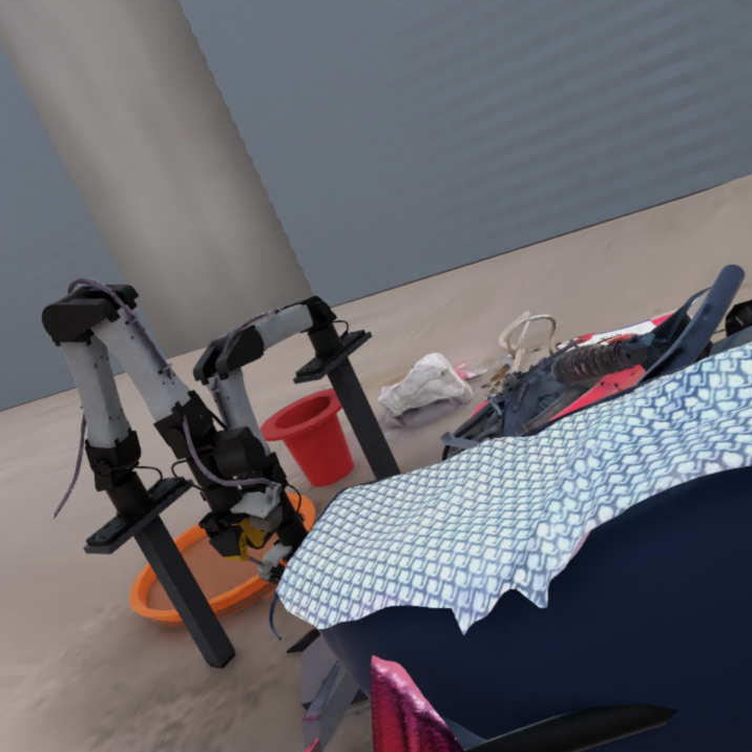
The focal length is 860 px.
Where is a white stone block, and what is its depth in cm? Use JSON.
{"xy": [438, 395], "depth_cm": 225.9}
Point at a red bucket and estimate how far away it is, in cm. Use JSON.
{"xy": [306, 441], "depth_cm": 211.2}
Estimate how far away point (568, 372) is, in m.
1.418
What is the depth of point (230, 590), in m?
1.745
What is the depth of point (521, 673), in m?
0.779
